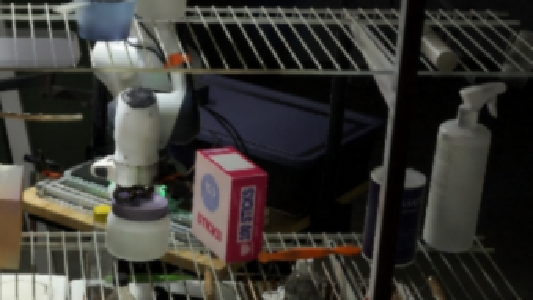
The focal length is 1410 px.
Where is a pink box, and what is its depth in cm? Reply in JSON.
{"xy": [225, 230], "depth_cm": 218.5}
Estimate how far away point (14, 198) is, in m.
2.092
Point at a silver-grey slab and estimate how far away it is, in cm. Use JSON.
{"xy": [10, 46], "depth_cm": 191.5}
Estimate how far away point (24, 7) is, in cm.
212.2
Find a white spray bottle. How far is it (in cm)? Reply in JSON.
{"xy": [467, 150], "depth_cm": 219.7}
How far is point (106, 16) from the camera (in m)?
1.935
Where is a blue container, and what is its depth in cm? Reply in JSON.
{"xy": [102, 22], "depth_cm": 194.0}
